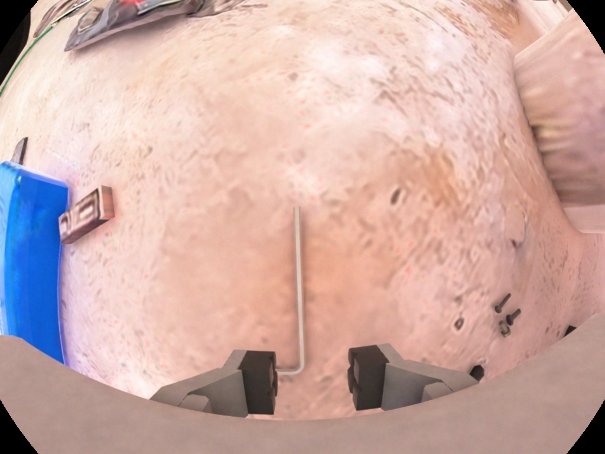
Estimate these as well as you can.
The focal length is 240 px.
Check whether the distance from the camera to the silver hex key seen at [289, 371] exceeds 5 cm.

yes

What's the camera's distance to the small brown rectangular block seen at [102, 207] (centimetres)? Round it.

about 13 cm

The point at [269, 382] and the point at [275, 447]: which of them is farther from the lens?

the point at [269, 382]

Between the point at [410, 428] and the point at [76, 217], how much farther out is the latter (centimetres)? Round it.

about 11 cm

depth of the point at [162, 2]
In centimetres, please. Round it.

about 15 cm

